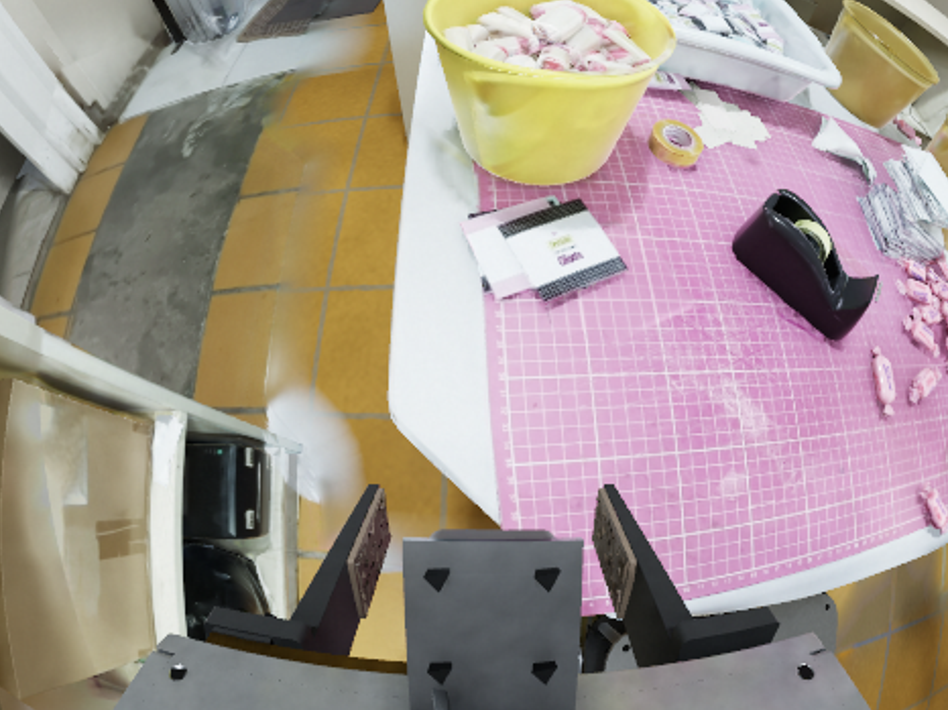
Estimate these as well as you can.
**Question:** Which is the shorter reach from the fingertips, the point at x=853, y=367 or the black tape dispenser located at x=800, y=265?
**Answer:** The black tape dispenser located at x=800, y=265

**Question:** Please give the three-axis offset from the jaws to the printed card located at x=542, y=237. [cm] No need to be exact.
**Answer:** Right 3 centimetres, up 11 centimetres and forward 16 centimetres

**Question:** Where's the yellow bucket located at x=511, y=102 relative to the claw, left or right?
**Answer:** Right

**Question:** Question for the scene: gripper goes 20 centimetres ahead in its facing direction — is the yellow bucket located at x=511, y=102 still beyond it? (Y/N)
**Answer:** N

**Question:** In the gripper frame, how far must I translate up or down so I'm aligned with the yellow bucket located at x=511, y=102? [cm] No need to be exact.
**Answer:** Up 18 centimetres

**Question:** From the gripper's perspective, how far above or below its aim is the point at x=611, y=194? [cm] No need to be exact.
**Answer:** Up 14 centimetres

